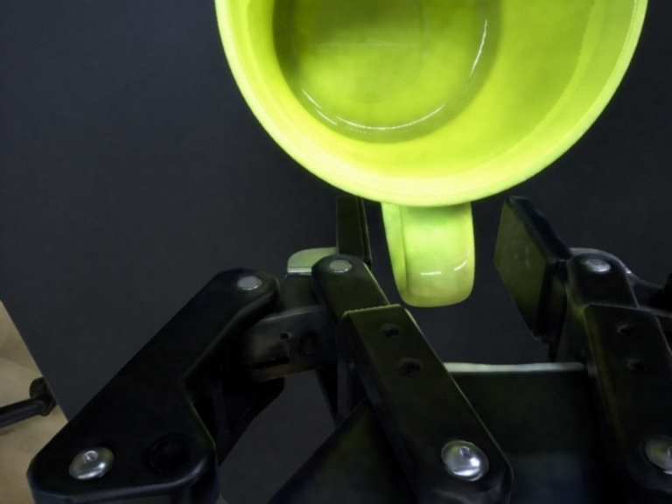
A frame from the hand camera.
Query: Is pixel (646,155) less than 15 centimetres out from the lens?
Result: no
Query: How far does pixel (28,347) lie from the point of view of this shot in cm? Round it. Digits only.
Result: 24
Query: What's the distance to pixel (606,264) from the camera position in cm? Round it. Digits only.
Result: 13
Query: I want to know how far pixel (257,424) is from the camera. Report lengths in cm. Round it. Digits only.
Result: 25
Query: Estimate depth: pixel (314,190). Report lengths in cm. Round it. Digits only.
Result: 22
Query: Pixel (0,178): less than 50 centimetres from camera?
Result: yes
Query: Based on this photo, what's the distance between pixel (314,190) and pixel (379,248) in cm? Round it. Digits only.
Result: 3
